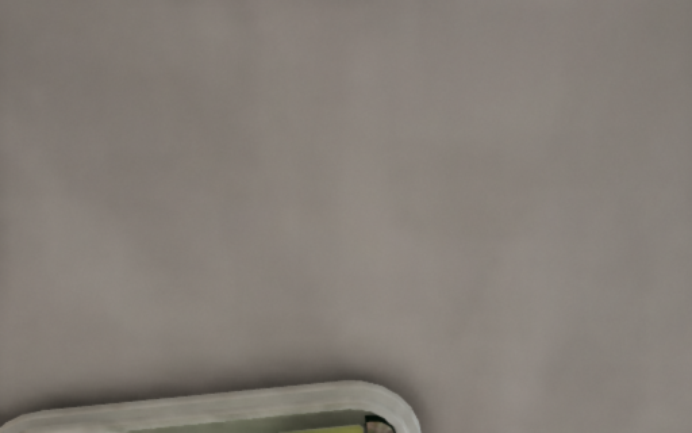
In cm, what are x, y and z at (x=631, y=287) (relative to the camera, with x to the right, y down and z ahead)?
(3.7, 0.9, 9.6)

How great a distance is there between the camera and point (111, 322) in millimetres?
95

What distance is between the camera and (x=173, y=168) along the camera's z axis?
0.290ft

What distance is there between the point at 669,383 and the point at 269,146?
62 mm

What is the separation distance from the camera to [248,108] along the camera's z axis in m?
0.087

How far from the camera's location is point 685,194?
93 millimetres

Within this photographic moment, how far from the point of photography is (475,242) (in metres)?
0.093

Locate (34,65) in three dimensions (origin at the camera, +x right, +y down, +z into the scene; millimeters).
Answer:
(-35, -17, 84)

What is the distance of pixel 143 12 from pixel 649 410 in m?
0.082

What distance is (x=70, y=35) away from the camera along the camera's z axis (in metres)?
0.083

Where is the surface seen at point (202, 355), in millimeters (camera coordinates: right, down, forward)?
(-18, 18, 97)

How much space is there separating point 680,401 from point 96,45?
0.087 meters

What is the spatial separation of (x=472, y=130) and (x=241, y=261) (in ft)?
0.105

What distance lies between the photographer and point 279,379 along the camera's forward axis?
0.098m

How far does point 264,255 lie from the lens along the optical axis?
93 millimetres

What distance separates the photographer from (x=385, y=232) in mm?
92

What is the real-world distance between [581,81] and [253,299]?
4.7cm
